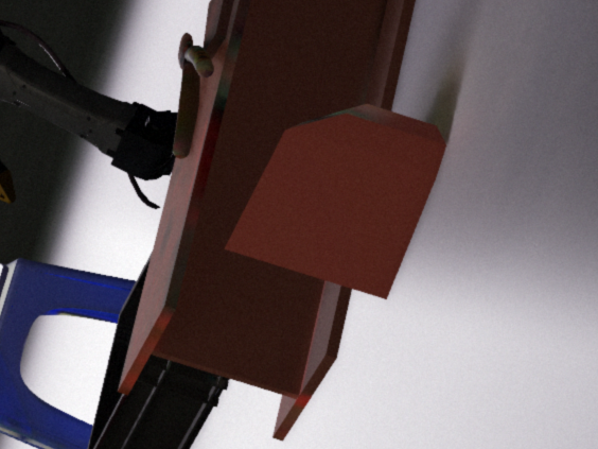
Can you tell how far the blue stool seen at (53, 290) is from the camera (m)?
The blue stool seen at (53, 290) sits about 5.39 m away.

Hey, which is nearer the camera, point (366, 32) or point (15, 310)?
Point (366, 32) is closer.

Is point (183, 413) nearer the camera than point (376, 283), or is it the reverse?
Point (376, 283) is nearer.

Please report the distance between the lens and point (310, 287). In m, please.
Estimated at 4.39 m.

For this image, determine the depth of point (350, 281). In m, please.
I'd estimate 4.05 m.

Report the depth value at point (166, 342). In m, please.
4.32 m, roughly.

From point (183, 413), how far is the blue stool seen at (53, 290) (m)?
The distance is about 0.39 m.

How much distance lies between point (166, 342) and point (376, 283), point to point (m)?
The distance is about 0.35 m.

